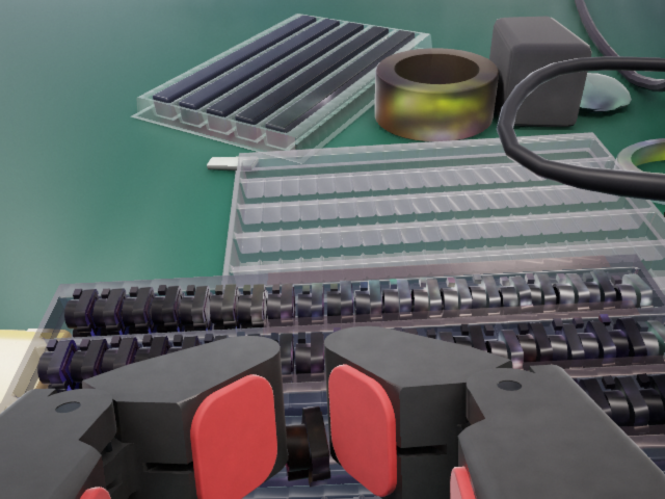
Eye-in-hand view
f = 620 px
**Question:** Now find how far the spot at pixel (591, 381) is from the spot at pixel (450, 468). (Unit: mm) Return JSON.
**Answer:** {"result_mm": 112}

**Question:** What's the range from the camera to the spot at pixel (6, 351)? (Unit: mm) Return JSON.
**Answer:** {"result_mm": 339}

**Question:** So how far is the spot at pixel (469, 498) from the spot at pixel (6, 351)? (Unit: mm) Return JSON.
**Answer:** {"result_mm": 301}

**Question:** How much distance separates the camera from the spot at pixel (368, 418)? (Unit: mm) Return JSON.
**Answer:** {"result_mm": 171}

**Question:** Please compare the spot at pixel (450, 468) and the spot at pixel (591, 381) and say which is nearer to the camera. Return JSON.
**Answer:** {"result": "spot at pixel (450, 468)"}

